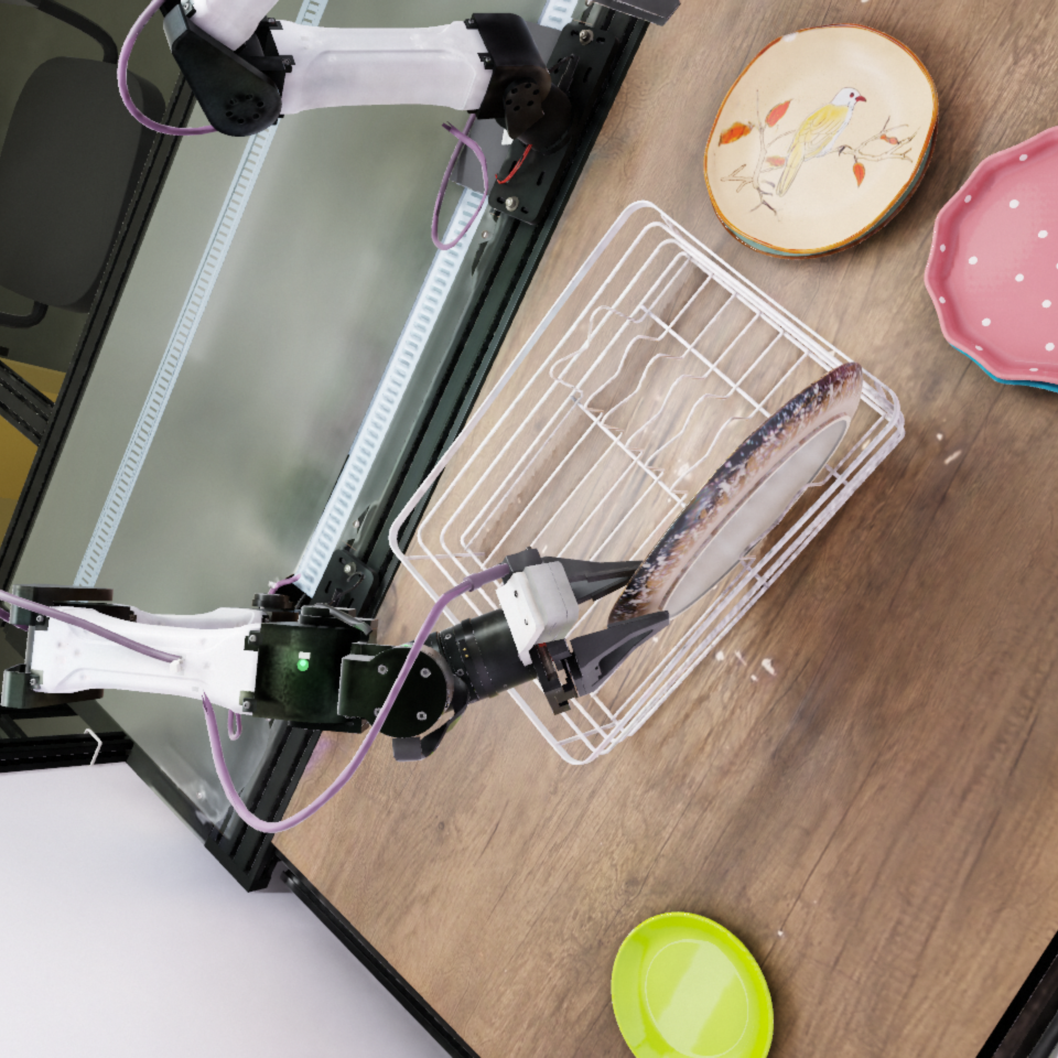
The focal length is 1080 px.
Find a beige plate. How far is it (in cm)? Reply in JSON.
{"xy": [798, 103], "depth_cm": 95.6}
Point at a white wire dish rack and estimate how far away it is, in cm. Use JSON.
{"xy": [700, 259], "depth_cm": 95.8}
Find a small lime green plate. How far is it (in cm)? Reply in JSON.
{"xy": [669, 995], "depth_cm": 96.5}
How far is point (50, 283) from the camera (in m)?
2.102
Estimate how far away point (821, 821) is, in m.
0.908
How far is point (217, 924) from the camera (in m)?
1.195
